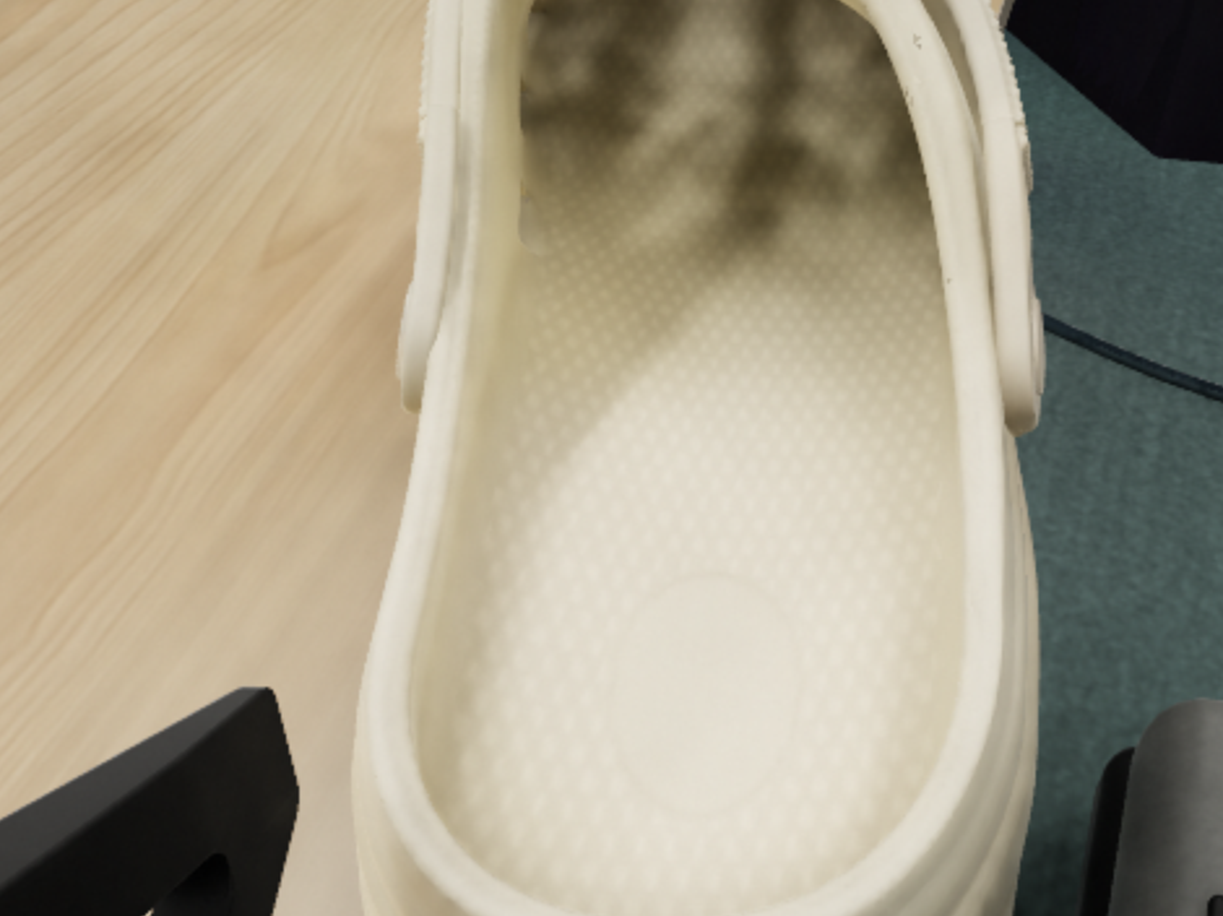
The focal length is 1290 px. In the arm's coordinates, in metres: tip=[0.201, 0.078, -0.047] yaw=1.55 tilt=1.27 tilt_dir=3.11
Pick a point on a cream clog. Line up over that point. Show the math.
Cream clog: at (594, 802)
Spot straight below the gripper: (767, 909)
Gap right in the image ~ -0.021 m
Gap up in the image ~ 0.015 m
Image right, in the arm's axes = (cos(yaw), sin(yaw)) = (cos(1.55), sin(1.55)) = (0.021, 1.000)
Image up, in the arm's axes = (-sin(yaw), cos(yaw)) = (-1.000, 0.021)
Move = gap right * image right + gap up * image up = -0.021 * (0.021, 1.000) + 0.015 * (-1.000, 0.021) = (-0.015, -0.021) m
Target = tip + move = (0.201, 0.078) + (-0.015, -0.021) = (0.186, 0.057) m
Distance to move = sqrt((-0.015)**2 + (-0.021)**2) = 0.026 m
Lined up before moving (within 0.02 m)? 0.026 >= 0.02, so no
